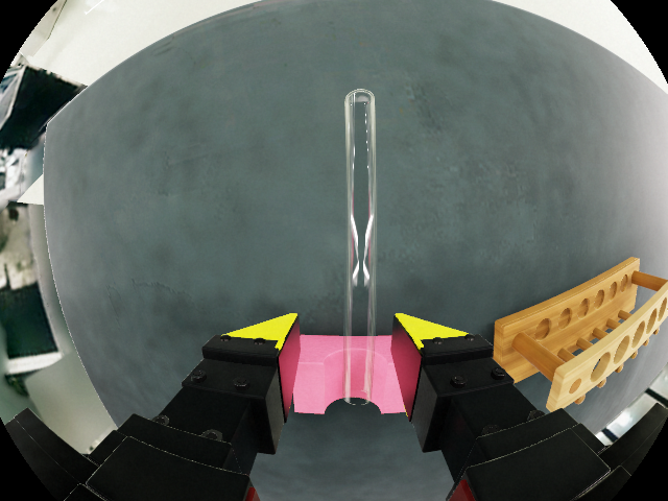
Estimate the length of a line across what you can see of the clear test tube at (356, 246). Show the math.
Actual span ≈ 1.9 cm
Opposite edges: (344, 246), (377, 247)
Span in the image = √((377 − 344)² + (247 − 246)²) = 33 px
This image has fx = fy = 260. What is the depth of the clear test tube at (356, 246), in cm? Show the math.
Distance from the camera = focal length × actual span ÷ span in the image = 260 × 1.9 ÷ 33 = 15.0 cm
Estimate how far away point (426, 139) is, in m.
0.157
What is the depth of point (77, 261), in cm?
17.9
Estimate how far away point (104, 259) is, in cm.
17.7
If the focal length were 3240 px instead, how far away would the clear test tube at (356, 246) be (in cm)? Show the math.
Distance from the camera = focal length × actual span ÷ span in the image = 3240 × 1.9 ÷ 33 = 186.5 cm
